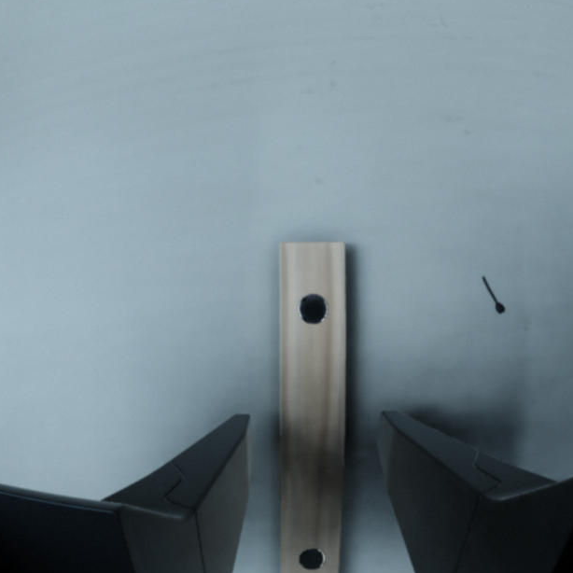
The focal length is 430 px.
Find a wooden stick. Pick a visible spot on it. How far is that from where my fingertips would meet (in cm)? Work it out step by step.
Where the fingertips would meet: at (315, 431), depth ≈ 10.9 cm
Wooden stick: at (308, 261), depth ≈ 11.2 cm
Ahead = object depth - fingertip depth = 11.2 - 10.9 = 0.3 cm
Right of the fingertips ≈ -0.2 cm
Down from the fingertips ≈ -4.5 cm
Straight-line distance = √(ahead² + right² + down²) = √(0.3² + (-0.2)² + (-4.5)²) = 4.5 cm
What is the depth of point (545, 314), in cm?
11.7
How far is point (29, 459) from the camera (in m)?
0.119
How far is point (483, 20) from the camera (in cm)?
12.0
